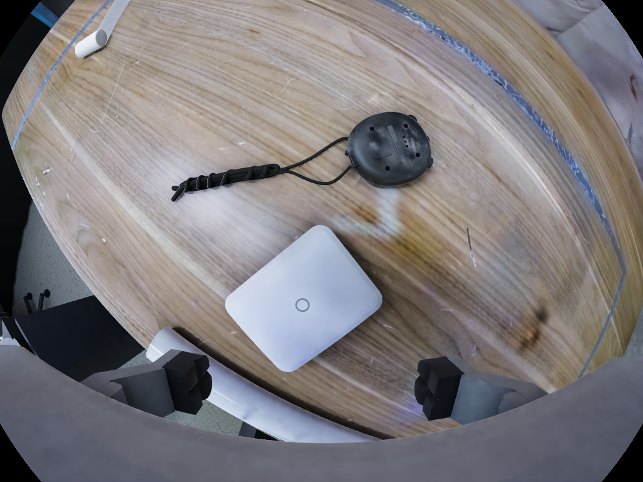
Input: Quick one: depth of the spot at 215,423? Measure in cm. Round it. Reply in plain English.
Output: Looks like 109 centimetres.
Input: Quick one: depth of the black stopwatch at pixel 370,154? Measure in cm. Round it. Reply in plain English.
Output: Looks like 18 centimetres.
Input: Quick one: depth of the spot at 210,208? Measure in cm. Round it. Reply in plain English.
Output: Looks like 20 centimetres.
